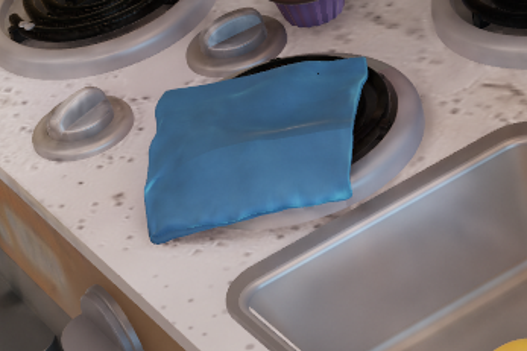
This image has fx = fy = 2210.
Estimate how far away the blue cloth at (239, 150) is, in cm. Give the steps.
Physical size: about 10.4 cm
Edges: (147, 170), (353, 126)
Size in the image = sqrt((353 - 147)^2 + (170 - 126)^2) = 211 px
Depth = focal length * physical size / size in the image = 2210 * 10.4 / 211 = 108.9 cm
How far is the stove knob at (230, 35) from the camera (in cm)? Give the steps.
Physical size: about 3.6 cm
Edges: (202, 50), (262, 20)
Size in the image = sqrt((262 - 202)^2 + (50 - 20)^2) = 67 px
Depth = focal length * physical size / size in the image = 2210 * 3.6 / 67 = 118.7 cm
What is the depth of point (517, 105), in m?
1.059
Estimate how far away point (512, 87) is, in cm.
107.2
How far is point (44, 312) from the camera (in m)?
1.242
